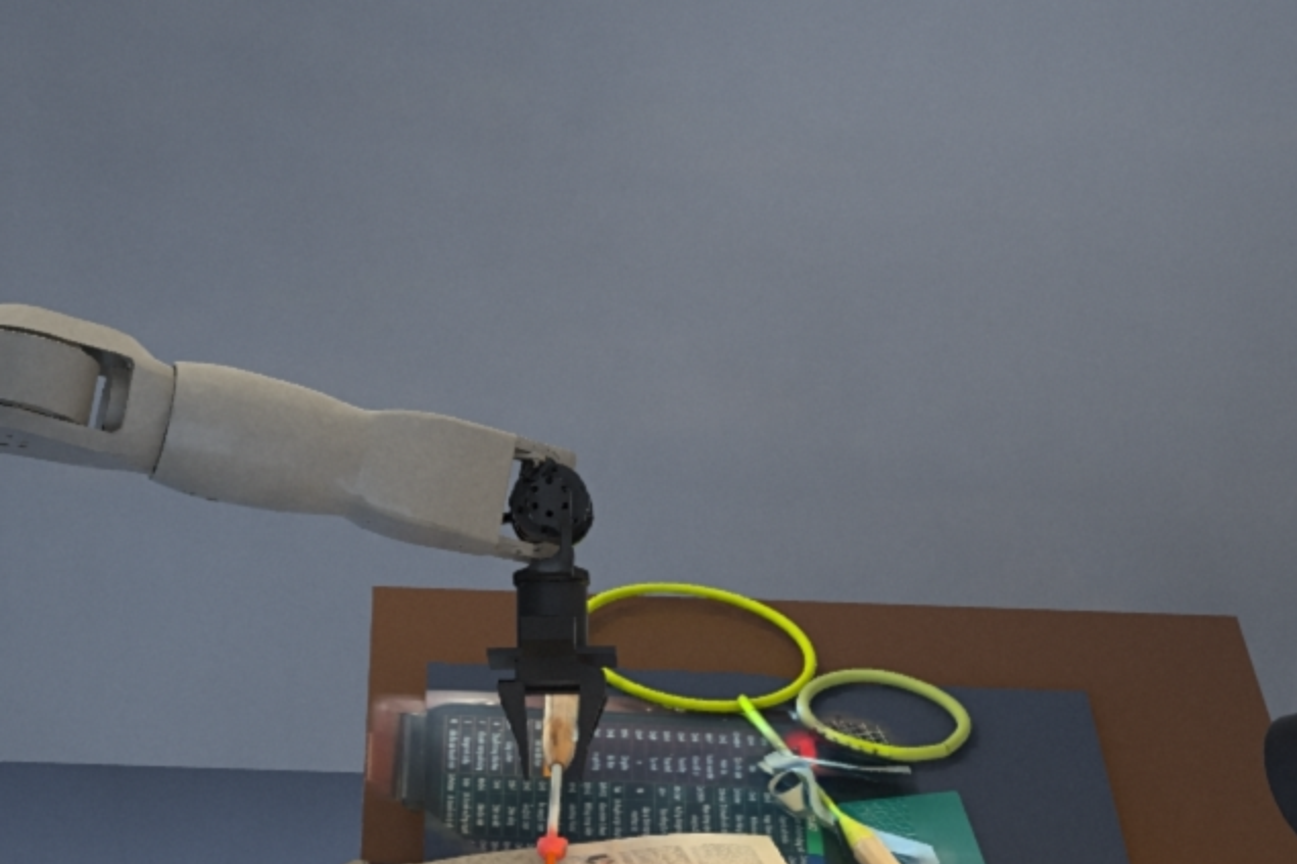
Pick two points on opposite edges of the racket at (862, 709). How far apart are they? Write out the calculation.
Actual span ≈ 15.1 cm
Opposite edges: (798, 693), (968, 735)
Apparent span = √((968 - 798)² + (735 - 693)²) = 175 px
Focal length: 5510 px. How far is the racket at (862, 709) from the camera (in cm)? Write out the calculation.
Distance from the camera = focal length × actual span / apparent span = 5510 × 15.1 / 175 = 475.4 cm
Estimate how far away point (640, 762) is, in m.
4.48
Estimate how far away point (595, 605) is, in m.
4.75
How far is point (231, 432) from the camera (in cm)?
428.5
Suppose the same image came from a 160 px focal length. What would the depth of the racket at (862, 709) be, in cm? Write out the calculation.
Distance from the camera = focal length × actual span / apparent span = 160 × 15.1 / 175 = 13.8 cm
